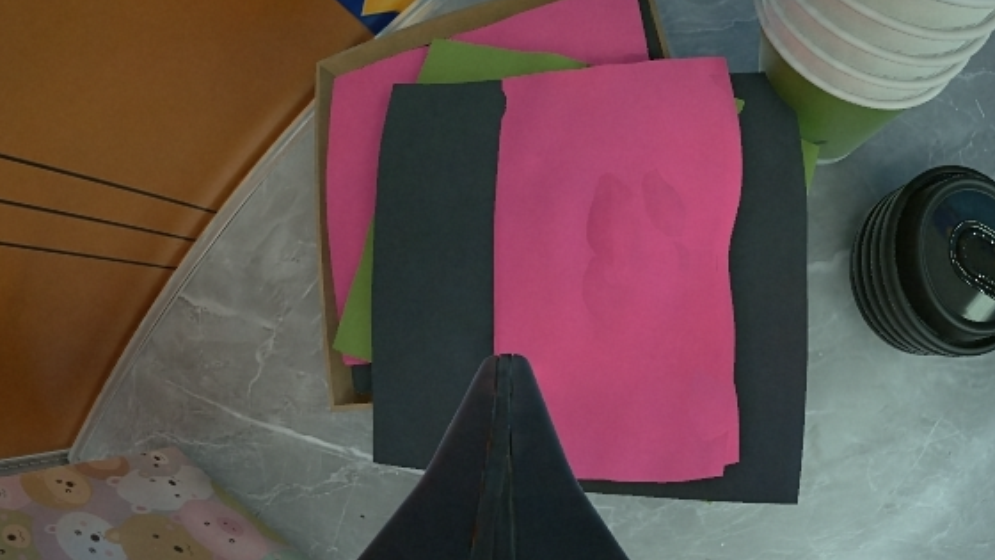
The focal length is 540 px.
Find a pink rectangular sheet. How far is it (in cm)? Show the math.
Position in the image: (624, 294)
Edges: (494, 269), (728, 269)
Apparent size = 728 - 494 = 234 px
True size ≈ 9.8 cm
Distance = focal length * true size / apparent size = 540 * 9.8 / 234 = 22.6 cm
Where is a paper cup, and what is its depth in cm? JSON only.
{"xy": [898, 70], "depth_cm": 13.4}
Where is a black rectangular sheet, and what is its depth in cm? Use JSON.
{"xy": [411, 390], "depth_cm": 24.8}
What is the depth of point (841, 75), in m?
0.153
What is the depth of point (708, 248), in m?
0.204
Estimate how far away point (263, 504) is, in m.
0.348
